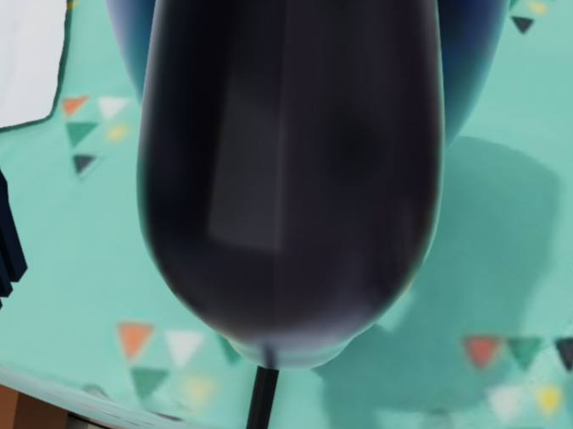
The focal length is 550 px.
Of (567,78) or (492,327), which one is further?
(567,78)

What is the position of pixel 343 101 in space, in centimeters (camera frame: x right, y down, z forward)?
(0.7, -1.4, 6.5)

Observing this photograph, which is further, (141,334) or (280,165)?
(141,334)

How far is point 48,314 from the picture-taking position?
242 millimetres

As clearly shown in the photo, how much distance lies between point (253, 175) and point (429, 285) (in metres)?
0.19

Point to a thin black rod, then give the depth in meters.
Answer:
[261,401], 0.214 meters

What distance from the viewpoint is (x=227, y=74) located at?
0.07 m

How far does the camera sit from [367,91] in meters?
0.07

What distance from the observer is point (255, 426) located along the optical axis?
21.0cm

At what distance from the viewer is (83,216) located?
10.42 inches

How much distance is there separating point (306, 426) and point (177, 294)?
15.1cm

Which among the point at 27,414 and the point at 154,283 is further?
the point at 27,414

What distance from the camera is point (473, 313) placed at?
23.5cm

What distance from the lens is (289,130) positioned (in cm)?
6.6

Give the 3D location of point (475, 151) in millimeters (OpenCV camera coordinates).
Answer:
(98, -34, 274)

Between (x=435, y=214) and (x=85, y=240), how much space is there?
21.5 cm

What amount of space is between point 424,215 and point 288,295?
0.02 meters

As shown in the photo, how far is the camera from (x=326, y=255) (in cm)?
7.4
